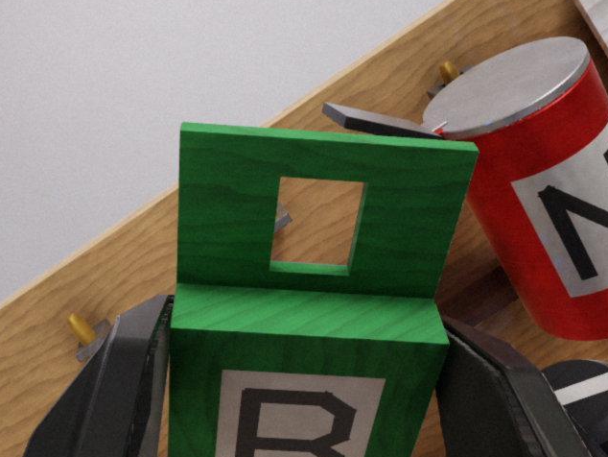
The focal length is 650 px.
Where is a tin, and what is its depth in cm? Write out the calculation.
Location: (604, 275)
Endpoints: (454, 79), (568, 339)
Size in pixels = √((568 - 454)² + (339 - 79)²) = 284 px
True size ≈ 7.8 cm
Depth = focal length · true size / size in pixels = 650 · 7.8 / 284 = 17.9 cm
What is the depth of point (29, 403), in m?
0.217
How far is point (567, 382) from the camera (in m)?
0.120
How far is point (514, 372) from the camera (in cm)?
9.1
